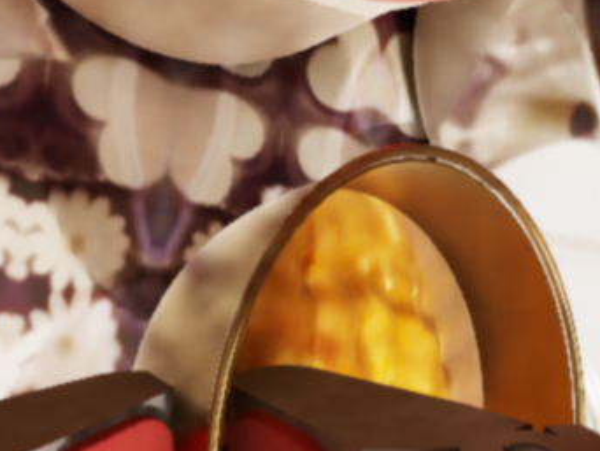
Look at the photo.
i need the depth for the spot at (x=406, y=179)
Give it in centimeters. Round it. 17
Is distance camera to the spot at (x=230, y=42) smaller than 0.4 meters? Yes
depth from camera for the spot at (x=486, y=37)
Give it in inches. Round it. 10
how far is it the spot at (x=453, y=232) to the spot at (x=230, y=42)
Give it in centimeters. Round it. 9
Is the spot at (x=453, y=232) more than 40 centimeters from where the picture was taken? No
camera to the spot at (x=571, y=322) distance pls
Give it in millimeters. 186
